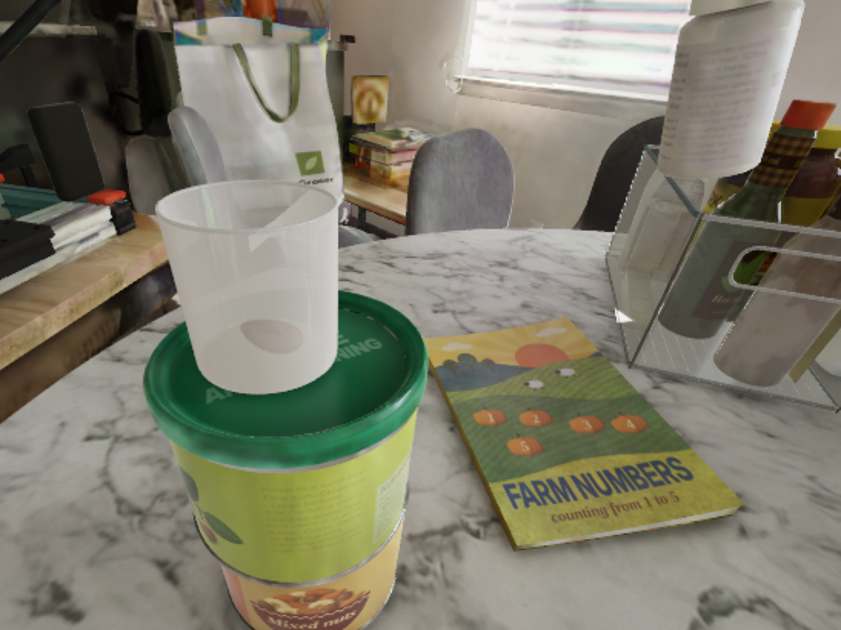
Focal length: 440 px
Tell me how wide the white scoop is. A rough figure will do. 4 centimeters
